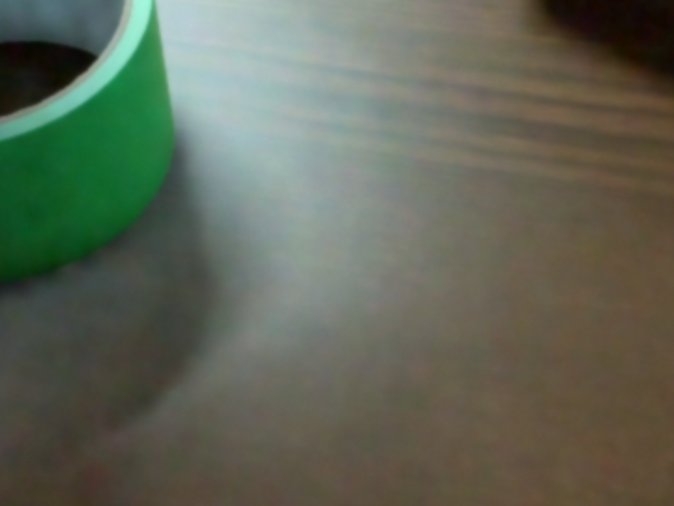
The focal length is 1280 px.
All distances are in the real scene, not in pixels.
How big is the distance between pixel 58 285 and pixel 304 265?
0.059m

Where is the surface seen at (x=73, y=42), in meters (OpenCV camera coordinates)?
(-0.074, -0.059, 0.352)

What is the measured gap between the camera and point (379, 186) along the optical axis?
0.325 m

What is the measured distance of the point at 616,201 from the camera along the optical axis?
322 mm

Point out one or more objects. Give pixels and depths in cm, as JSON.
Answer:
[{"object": "green tape roll", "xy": [85, 175], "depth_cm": 29.1}]

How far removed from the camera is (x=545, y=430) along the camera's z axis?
28.5cm

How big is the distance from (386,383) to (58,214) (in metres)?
0.085

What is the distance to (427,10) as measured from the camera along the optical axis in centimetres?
36.3

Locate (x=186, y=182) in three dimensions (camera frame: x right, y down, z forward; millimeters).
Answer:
(-39, -18, 326)

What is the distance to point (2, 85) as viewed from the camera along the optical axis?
34.7 centimetres

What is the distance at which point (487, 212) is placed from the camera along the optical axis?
0.320 metres

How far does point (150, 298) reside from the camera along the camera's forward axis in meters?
0.305

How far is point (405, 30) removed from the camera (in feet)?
1.174

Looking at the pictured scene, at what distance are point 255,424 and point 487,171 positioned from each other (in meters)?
0.091

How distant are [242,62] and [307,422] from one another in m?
0.112
